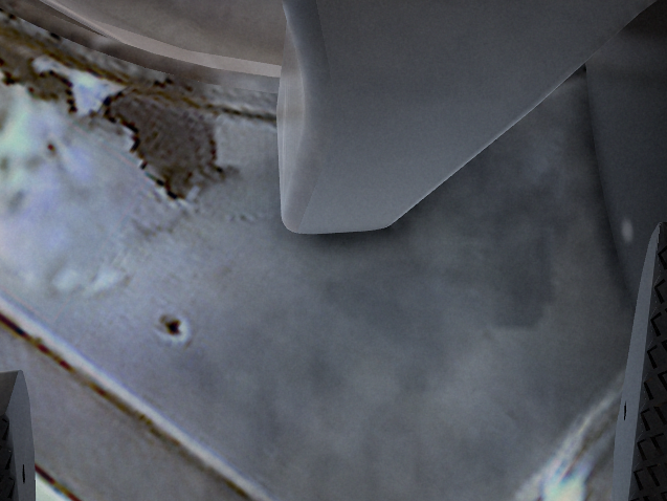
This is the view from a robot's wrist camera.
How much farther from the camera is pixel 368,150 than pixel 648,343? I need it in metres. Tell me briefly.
Around 0.021 metres, I think.
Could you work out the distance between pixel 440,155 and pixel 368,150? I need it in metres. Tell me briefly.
My estimate is 0.010 metres.
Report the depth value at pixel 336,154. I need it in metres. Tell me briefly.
I'd estimate 0.085 metres.
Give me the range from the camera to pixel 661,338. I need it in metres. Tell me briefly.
0.061 metres.
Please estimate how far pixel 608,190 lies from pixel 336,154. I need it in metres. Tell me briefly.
Close to 0.071 metres.
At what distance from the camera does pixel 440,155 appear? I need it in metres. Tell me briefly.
About 0.088 metres.
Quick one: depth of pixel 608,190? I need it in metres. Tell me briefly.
Maybe 0.133 metres.
